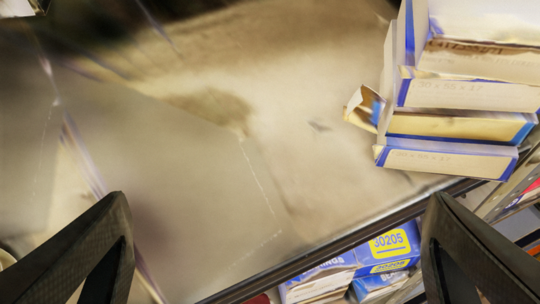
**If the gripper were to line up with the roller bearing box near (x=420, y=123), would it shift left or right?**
right

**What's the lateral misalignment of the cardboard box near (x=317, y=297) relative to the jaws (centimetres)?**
right by 4.6 cm

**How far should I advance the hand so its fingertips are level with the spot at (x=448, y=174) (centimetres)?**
8.4 cm

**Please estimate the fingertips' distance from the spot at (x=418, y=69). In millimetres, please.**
101 mm

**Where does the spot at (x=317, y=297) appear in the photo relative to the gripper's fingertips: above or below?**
below

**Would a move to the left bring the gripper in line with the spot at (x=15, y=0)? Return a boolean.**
true

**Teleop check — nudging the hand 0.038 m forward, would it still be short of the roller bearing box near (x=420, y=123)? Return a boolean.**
true

